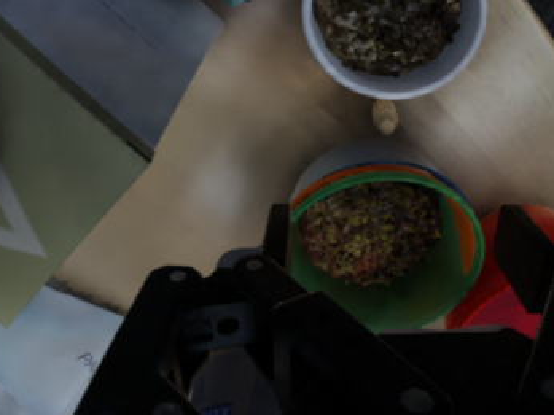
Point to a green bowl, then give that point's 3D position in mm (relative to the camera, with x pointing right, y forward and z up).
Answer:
[349, 172], at (36, 231, 17)

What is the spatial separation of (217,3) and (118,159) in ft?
0.505

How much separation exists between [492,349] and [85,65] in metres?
0.125

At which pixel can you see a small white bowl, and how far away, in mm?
(394,91), 204 mm

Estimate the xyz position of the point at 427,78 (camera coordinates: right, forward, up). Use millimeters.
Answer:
(70, 205, 59)

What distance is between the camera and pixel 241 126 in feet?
0.913

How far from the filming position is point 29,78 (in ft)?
0.346

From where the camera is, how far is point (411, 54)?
0.203 m

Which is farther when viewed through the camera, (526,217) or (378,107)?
(378,107)

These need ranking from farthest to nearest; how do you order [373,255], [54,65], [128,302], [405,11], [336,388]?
[128,302] > [373,255] > [405,11] > [54,65] > [336,388]

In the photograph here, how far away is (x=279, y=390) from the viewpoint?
10.5 cm

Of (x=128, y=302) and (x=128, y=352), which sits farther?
(x=128, y=302)

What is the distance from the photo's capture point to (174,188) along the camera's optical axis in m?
0.307

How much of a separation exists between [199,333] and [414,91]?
5.78 inches

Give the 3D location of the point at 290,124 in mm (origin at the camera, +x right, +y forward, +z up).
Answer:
(8, 276, 49)

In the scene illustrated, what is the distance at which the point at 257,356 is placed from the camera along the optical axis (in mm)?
116

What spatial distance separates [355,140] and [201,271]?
0.153 metres

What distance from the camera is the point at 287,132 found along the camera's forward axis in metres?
0.279

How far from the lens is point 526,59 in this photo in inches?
9.50
